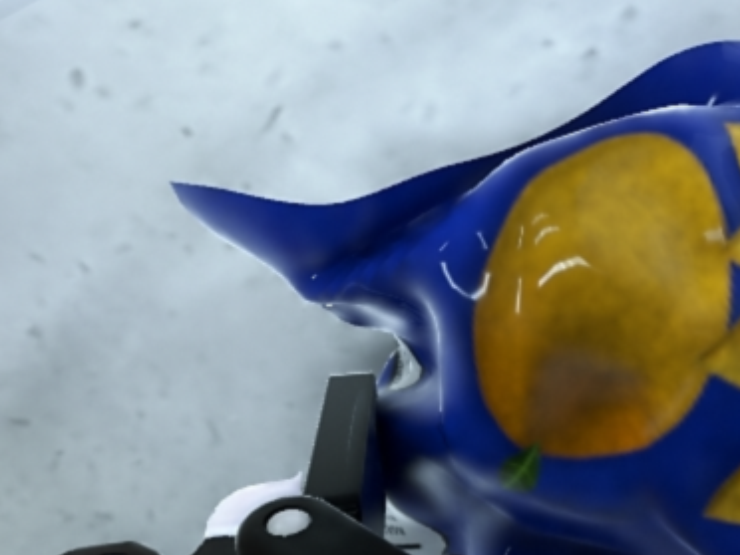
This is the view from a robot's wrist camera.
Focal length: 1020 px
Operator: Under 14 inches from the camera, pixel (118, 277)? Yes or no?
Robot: yes
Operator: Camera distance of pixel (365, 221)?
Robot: 4.2 inches
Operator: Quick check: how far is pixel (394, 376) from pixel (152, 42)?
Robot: 2.6 inches
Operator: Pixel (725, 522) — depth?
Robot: 4.0 inches
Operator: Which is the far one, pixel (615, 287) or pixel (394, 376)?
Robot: pixel (394, 376)
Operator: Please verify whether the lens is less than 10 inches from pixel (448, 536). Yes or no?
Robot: yes
